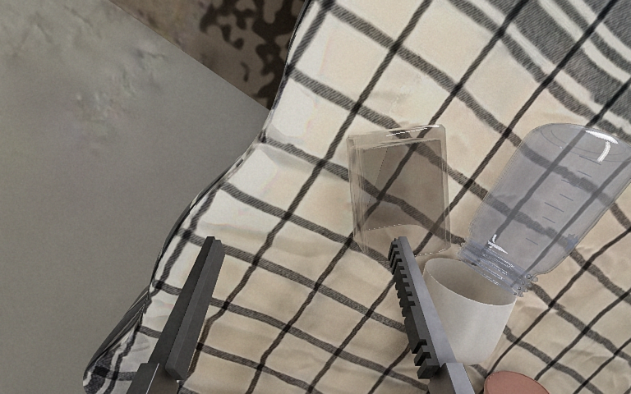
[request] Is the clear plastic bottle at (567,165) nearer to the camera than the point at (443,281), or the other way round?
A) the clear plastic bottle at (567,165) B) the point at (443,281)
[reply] A)
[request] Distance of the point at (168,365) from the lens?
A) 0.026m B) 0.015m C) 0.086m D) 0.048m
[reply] C)
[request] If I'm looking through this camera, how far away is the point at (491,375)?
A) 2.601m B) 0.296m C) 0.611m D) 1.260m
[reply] B)
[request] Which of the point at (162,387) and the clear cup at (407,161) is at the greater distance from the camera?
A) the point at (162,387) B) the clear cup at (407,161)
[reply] B)
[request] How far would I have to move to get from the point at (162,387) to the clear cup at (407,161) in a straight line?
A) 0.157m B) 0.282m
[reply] A)
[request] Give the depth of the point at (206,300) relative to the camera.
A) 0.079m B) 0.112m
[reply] B)
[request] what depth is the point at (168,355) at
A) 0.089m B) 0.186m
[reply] A)
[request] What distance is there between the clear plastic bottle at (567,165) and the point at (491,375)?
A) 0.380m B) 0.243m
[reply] B)
